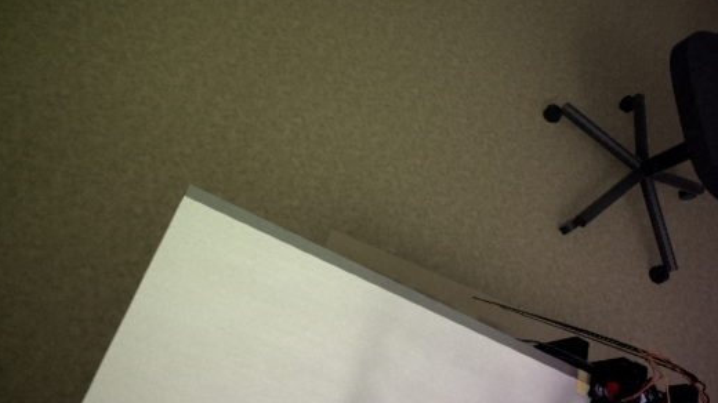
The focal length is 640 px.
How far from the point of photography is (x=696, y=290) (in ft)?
6.65

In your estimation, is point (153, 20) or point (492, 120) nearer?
point (153, 20)

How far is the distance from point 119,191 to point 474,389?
91.7 centimetres

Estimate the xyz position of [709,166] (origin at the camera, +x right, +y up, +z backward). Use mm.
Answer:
(825, 83, -1485)

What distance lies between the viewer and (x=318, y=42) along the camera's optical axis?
168.8cm

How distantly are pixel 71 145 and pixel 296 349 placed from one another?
0.91 metres

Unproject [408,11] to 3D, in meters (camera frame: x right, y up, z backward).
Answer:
(0.142, 0.549, -1.867)

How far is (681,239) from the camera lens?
2.08 m

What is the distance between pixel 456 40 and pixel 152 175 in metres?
0.99

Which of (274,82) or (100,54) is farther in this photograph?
(274,82)

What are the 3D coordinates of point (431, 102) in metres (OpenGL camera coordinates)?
(0.202, 0.275, -1.791)

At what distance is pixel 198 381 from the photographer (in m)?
0.58

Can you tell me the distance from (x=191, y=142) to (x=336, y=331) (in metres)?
0.90

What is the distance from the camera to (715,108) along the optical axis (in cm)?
154.8

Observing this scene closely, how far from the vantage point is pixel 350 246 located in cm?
152.9

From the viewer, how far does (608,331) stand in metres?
1.80

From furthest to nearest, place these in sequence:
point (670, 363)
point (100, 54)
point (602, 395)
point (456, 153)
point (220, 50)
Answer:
point (456, 153), point (220, 50), point (100, 54), point (670, 363), point (602, 395)

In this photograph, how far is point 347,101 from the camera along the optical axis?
166.6cm

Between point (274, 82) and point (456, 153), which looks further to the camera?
point (456, 153)

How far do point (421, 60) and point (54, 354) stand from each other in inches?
46.51

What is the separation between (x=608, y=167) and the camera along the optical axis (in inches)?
79.97

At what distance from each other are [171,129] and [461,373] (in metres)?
0.96

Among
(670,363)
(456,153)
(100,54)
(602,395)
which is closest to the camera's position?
(602,395)
